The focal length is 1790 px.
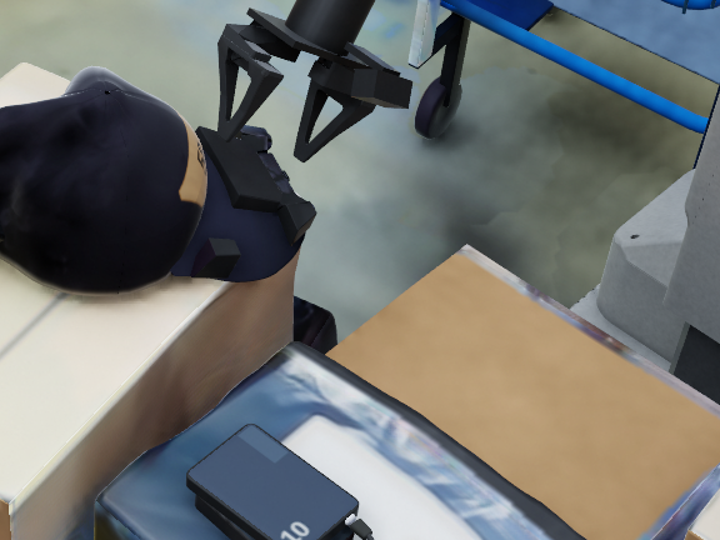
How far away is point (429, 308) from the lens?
1.58m

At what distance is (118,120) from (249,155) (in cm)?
19.3

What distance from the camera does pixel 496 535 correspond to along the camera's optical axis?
1.33m

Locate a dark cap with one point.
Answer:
(105, 178)

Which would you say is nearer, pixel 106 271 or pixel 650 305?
pixel 106 271

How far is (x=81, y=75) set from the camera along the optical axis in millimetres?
1354

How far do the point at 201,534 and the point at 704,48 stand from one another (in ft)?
4.49

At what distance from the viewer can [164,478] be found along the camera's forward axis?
1341mm

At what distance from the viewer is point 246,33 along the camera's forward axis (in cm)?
142.2

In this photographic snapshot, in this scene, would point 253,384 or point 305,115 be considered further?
point 305,115

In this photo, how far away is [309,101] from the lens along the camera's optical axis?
150.7 centimetres

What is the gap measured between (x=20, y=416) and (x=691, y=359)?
75.9cm

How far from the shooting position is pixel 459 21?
2.52m

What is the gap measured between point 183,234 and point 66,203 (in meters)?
0.10

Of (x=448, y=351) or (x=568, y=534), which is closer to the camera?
(x=568, y=534)

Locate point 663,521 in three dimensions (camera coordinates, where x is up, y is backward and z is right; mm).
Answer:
(-203, -1433, 244)

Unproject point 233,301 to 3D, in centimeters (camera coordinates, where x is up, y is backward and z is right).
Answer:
(-2.6, -146.2, -10.4)

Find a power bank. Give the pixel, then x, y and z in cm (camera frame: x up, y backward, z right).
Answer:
(265, 496), at (-16.5, -130.2, -6.9)

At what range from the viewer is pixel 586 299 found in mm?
2108
